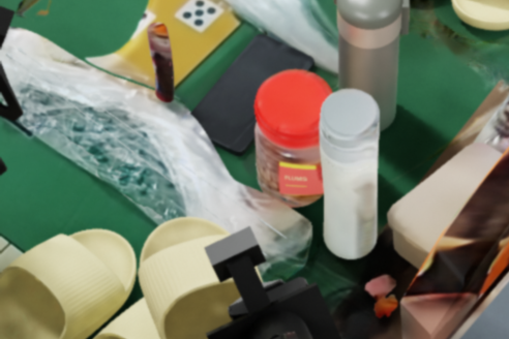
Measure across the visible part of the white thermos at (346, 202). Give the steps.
Physical size ≈ 5.5 cm
Opposite edges: (323, 202), (376, 203)
Size in the image = sqrt((376 - 323)^2 + (203 - 202)^2) = 53 px
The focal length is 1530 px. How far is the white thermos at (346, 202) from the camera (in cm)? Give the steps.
Depth = focal length * physical size / size in the image = 1530 * 5.5 / 53 = 158.8 cm
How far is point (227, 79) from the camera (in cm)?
175.2
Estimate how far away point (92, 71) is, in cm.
175.0
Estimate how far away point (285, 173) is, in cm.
161.1
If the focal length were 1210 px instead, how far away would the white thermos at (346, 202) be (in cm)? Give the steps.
Depth = focal length * physical size / size in the image = 1210 * 5.5 / 53 = 125.6 cm
